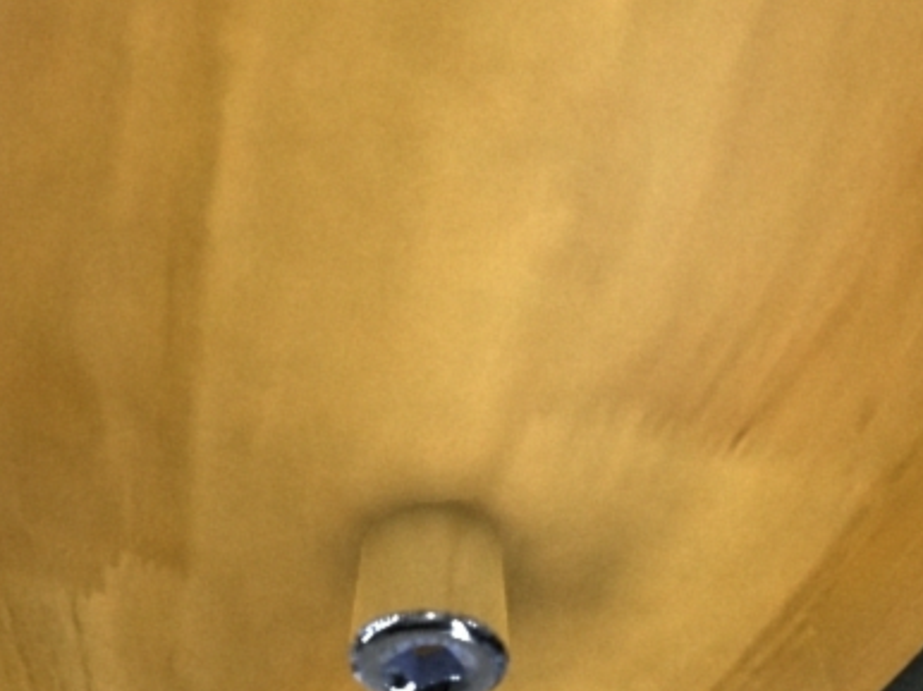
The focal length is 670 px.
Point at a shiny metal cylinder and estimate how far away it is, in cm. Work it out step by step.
Location: (422, 661)
Endpoints: (354, 606), (506, 606)
Span in the image = 506 - 354 = 152 px
Real span ≈ 2.6 cm
Depth = focal length · real span / span in the image = 670 · 2.6 / 152 = 11.5 cm
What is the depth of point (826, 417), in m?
0.11
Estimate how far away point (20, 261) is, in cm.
9.4
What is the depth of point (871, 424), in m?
0.12
